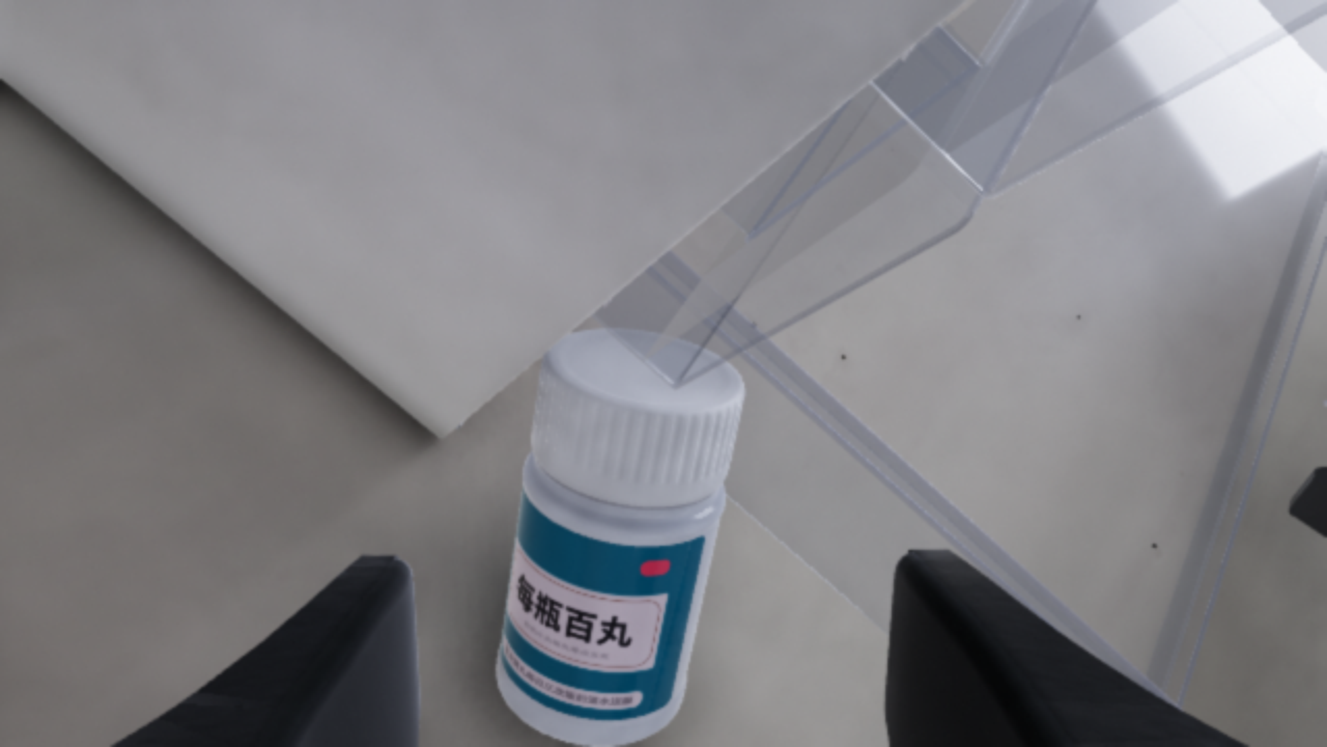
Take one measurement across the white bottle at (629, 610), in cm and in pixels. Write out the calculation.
Real size ≈ 3.5 cm
Edge pixels: (508, 589), (697, 622)
Size in pixels = √((697 - 508)² + (622 - 589)²) = 192 px
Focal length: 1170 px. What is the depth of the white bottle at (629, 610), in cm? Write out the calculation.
Depth = focal length · real size / size in pixels = 1170 · 3.5 / 192 = 21.3 cm
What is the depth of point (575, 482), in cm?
19.5
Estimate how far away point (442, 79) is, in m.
0.156
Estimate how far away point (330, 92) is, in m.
0.172
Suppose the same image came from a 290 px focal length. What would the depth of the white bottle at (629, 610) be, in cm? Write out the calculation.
Depth = focal length · real size / size in pixels = 290 · 3.5 / 192 = 5.3 cm
